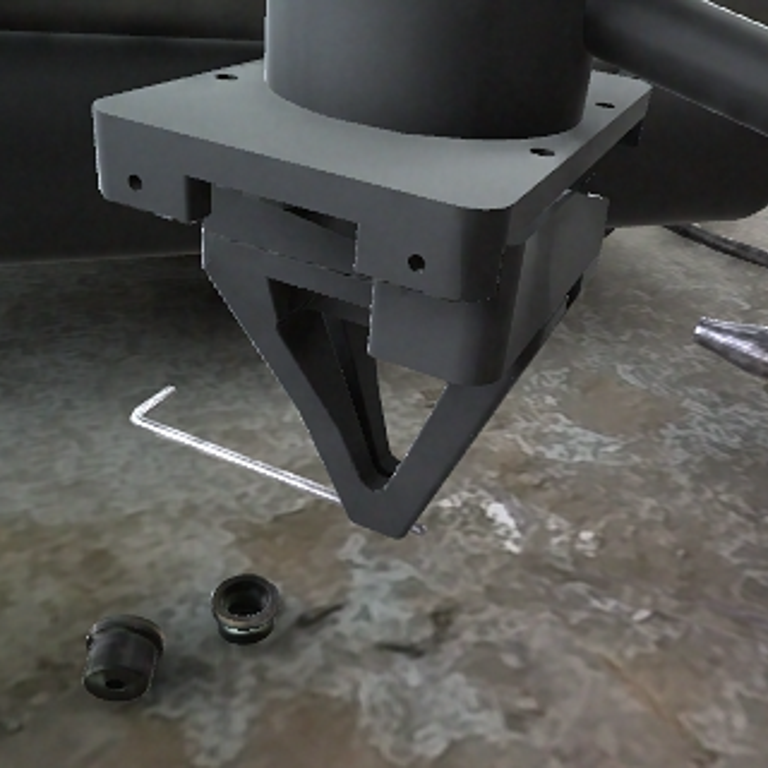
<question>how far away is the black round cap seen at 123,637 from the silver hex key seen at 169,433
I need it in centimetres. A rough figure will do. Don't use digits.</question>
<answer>Five centimetres.</answer>
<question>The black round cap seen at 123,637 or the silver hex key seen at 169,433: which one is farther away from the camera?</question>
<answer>The silver hex key.</answer>
